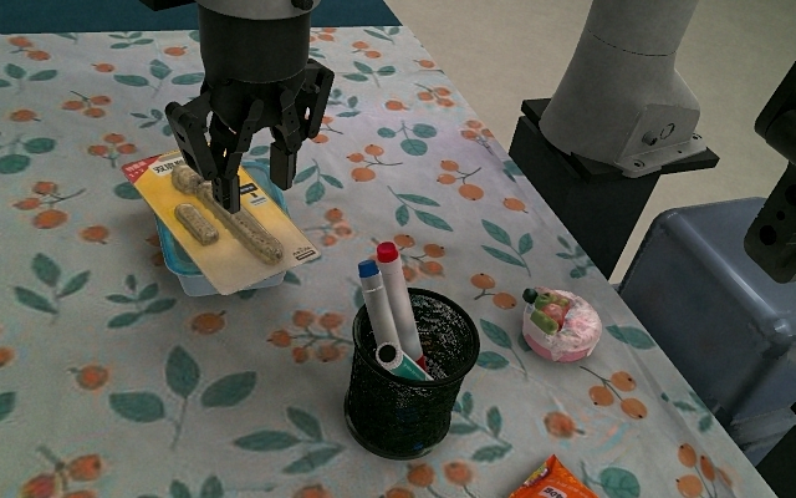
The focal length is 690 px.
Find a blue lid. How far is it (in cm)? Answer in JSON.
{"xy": [177, 260], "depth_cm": 56.6}
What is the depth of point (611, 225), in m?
0.93
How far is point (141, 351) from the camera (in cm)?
55.3
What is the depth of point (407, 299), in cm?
49.9
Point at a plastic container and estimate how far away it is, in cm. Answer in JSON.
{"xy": [199, 285], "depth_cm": 58.8}
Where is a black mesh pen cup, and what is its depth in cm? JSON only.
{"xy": [363, 390], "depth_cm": 48.5}
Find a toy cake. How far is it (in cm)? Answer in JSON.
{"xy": [570, 316], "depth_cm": 61.0}
